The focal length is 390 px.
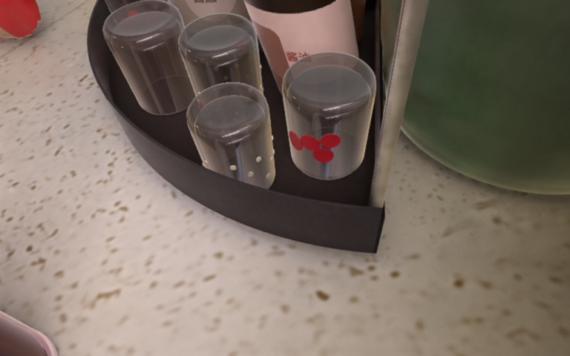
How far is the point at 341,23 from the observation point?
0.24 metres

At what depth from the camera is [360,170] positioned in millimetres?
263

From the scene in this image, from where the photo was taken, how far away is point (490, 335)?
0.20 metres

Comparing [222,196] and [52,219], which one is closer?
[222,196]

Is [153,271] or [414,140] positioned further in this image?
[414,140]

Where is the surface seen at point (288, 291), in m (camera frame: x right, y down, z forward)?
(0.002, 0.066, 0.228)

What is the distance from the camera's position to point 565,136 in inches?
7.19

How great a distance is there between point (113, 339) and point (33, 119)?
0.22 m

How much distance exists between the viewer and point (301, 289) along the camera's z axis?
0.748 feet

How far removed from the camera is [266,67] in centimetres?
34.1

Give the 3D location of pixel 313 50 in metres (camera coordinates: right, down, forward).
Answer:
(0.018, -0.079, 0.243)

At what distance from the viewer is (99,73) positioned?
0.31 m

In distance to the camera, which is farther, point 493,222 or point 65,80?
point 65,80

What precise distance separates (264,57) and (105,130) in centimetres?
14.8

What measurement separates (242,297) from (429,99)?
0.15m

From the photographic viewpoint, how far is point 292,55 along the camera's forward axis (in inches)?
9.76

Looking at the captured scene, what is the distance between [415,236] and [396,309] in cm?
4.9
